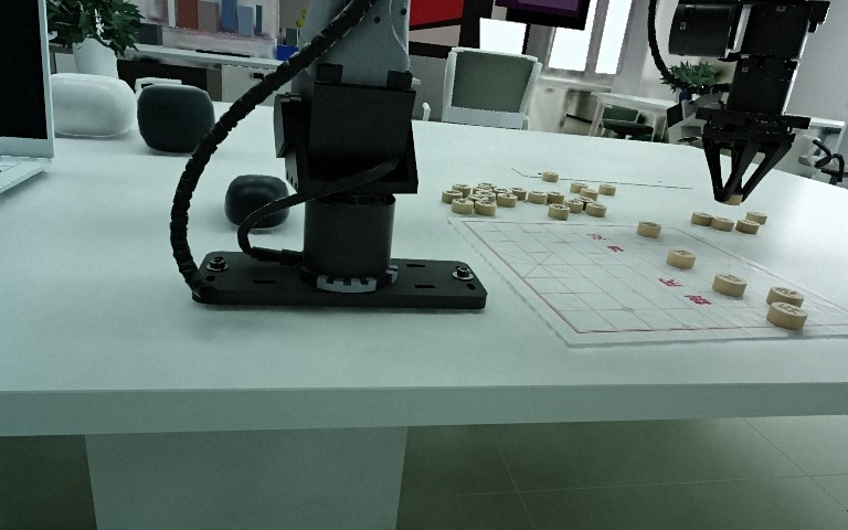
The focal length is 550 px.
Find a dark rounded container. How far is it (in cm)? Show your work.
Location: (183, 120)
Endpoints: (176, 83), (176, 153)
Size in the image = 153 - 83 = 70 px
Actual size ~ 9.7 cm
Distance from the camera = focal length * actual size / size in the image = 550 * 9.7 / 70 = 76.2 cm
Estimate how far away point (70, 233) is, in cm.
44.1
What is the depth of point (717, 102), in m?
0.637
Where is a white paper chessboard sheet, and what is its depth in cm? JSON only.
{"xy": [574, 277], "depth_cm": 46.8}
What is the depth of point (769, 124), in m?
0.568
